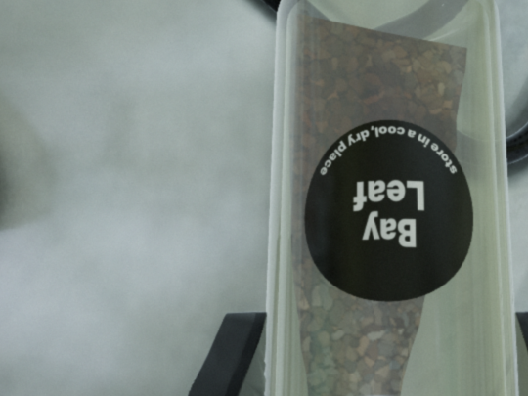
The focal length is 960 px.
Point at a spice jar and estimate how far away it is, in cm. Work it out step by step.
Position in the image: (344, 219)
Opposite edges: (269, 196), (508, 192)
Apparent span = √((508 − 269)² + (196 − 192)²) = 239 px
Actual span ≈ 4.0 cm
Distance from the camera = focal length × actual span / apparent span = 960 × 4.0 / 239 = 16.1 cm
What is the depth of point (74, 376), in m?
0.18
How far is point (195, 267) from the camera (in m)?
0.20
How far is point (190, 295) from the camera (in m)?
0.20
